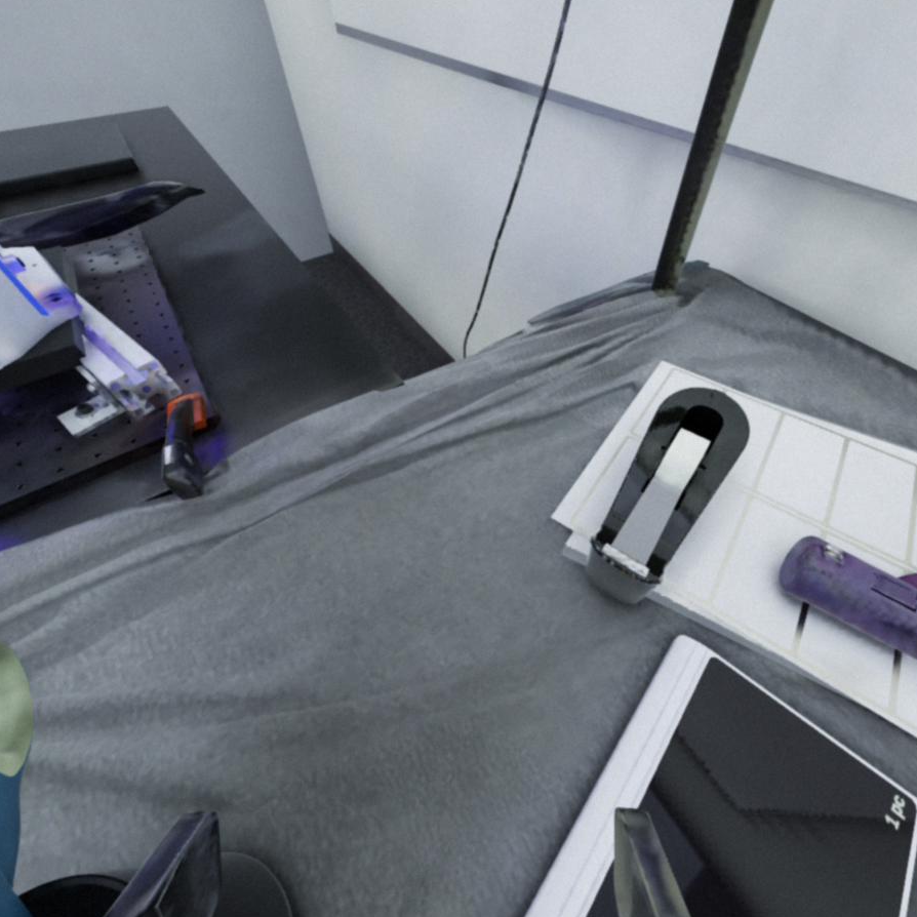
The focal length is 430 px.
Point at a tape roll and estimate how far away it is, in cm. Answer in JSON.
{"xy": [682, 461], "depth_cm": 26.8}
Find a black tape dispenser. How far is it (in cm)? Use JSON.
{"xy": [640, 522], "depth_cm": 24.7}
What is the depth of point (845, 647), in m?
0.26
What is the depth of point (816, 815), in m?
0.20
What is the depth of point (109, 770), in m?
0.23
